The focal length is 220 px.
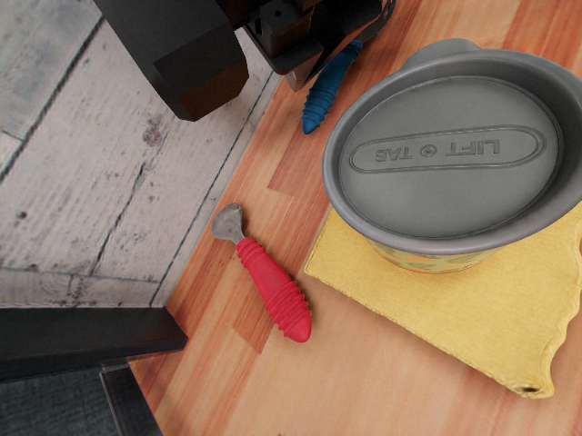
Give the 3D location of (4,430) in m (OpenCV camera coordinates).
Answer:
(-0.190, 0.141, 0.143)

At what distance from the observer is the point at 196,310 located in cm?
17.8

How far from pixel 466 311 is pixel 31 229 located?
0.736 ft

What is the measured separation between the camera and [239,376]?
0.464 feet

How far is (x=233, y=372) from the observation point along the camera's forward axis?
144mm

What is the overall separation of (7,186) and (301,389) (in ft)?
0.619

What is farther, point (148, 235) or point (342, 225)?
point (148, 235)

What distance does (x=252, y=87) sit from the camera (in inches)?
7.94

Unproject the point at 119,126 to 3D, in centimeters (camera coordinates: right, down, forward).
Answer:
(-10.9, -5.8, 13.8)

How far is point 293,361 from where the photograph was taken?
0.420 ft

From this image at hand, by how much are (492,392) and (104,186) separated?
0.228 m

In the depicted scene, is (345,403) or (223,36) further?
(345,403)

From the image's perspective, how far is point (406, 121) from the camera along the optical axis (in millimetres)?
75

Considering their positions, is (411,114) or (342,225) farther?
(342,225)

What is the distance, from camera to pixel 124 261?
163mm

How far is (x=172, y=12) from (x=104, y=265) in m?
0.160

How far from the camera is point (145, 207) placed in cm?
16.3
